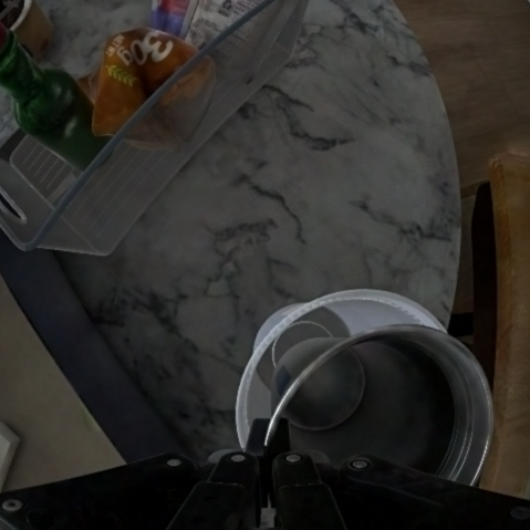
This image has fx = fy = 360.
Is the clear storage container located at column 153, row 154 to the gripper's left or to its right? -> left
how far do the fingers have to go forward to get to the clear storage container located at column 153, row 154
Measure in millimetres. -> 64 millimetres
